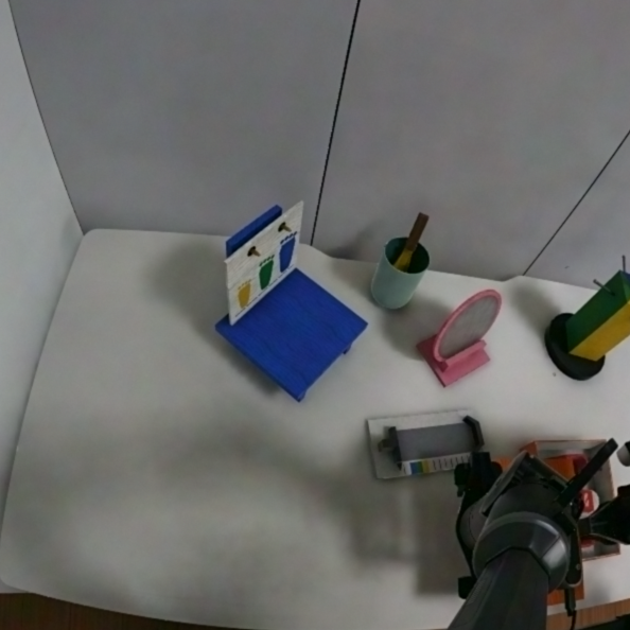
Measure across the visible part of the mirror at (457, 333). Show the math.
True size ≈ 13.4 cm
Edges: (434, 357), (499, 293)
Size in pixels = √((499 - 434)² + (357 - 293)²) = 91 px
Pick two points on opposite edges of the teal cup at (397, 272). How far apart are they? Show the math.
True size ≈ 6.9 cm
Edges: (377, 264), (419, 281)
Size in pixels = √((419 - 377)² + (281 - 264)²) = 45 px
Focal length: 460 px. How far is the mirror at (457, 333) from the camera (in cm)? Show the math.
Distance from the camera = focal length × true size / size in pixels = 460 × 13.4 / 91 = 67.7 cm
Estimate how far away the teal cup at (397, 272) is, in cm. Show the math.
Distance from the camera = focal length × true size / size in pixels = 460 × 6.9 / 45 = 70.5 cm
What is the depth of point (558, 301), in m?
0.802
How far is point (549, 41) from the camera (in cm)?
40.7
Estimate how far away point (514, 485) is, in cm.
27.8
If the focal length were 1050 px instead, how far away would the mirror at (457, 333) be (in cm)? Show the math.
Distance from the camera = focal length × true size / size in pixels = 1050 × 13.4 / 91 = 154.6 cm
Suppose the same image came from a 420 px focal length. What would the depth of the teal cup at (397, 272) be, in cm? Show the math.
Distance from the camera = focal length × true size / size in pixels = 420 × 6.9 / 45 = 64.4 cm
